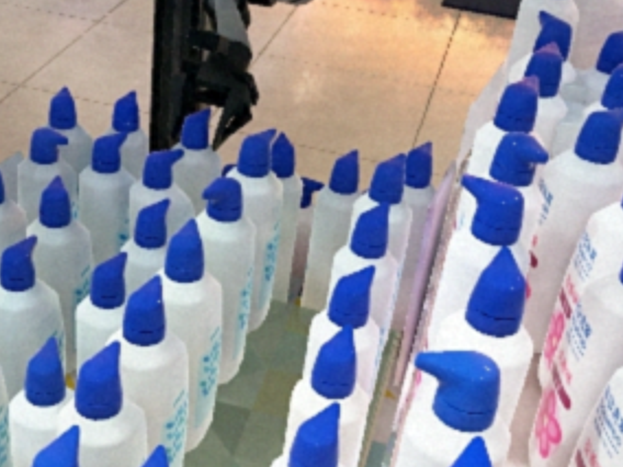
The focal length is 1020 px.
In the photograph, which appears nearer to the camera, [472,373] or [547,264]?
[472,373]

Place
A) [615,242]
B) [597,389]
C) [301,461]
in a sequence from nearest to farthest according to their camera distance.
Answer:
[301,461], [597,389], [615,242]

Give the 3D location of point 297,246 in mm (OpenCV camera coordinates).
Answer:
(-21, 20, 1515)

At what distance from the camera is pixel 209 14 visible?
1360 millimetres

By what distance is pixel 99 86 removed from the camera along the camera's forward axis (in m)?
3.158

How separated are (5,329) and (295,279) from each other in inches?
20.43

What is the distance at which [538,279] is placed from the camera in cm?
96.3

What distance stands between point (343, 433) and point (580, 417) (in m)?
0.180

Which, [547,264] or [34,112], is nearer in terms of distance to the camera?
[547,264]

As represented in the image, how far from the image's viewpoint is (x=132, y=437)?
0.769 m

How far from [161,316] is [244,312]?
26.5 cm

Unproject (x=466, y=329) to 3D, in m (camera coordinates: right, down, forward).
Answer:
(0.101, 0.063, 0.676)

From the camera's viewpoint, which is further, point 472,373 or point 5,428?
point 5,428

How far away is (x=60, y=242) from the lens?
111.1 cm

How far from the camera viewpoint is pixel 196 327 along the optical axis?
3.049ft

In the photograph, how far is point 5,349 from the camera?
3.388 feet

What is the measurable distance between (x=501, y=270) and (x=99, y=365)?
0.300m

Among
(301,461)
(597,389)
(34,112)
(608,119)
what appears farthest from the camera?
(34,112)

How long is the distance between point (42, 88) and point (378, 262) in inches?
92.07

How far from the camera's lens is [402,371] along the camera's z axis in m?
1.266

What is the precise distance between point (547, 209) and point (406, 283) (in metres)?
0.344

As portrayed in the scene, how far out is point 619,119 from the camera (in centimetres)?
89.6

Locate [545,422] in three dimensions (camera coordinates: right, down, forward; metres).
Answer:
(0.188, 0.153, 0.837)
